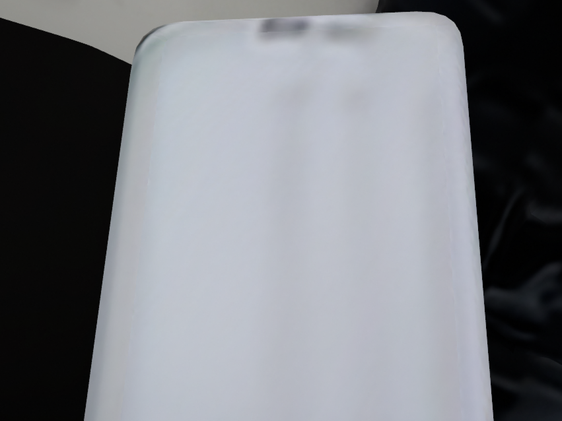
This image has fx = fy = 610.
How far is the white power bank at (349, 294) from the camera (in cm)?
11.0
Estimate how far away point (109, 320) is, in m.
0.109
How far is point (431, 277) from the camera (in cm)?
11.1
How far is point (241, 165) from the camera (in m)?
0.118
